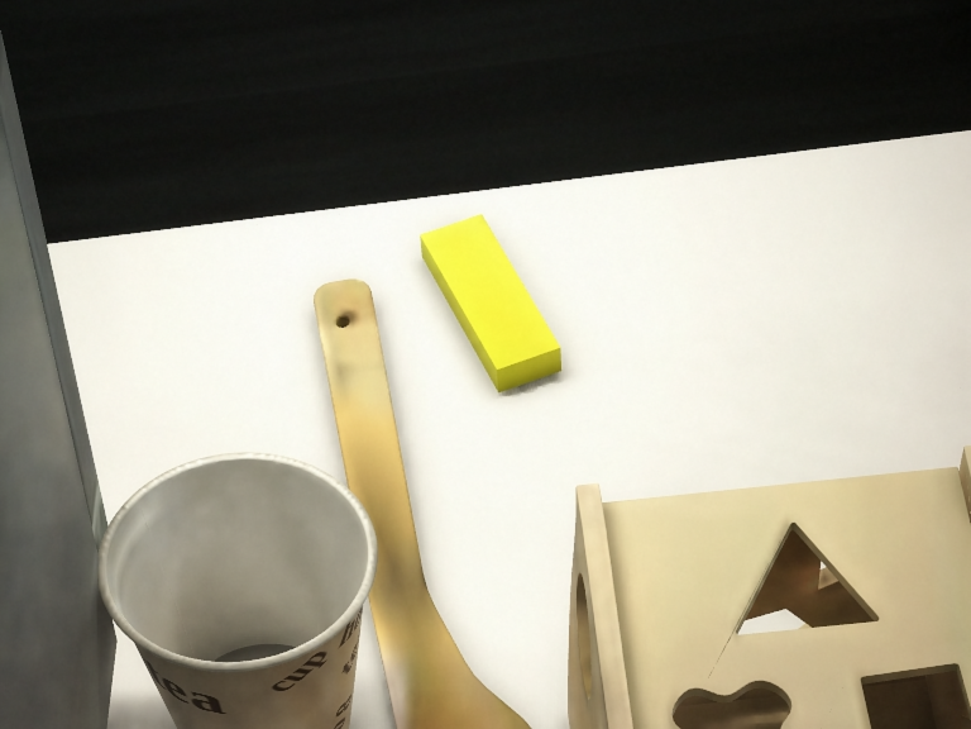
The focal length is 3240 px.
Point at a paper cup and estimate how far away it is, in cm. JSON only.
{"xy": [216, 560], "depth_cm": 117.7}
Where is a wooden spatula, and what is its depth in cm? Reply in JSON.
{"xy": [440, 670], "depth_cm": 120.7}
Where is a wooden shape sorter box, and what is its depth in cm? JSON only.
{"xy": [588, 670], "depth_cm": 111.8}
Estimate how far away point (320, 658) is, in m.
1.113
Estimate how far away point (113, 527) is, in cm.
112.4
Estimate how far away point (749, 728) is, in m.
1.187
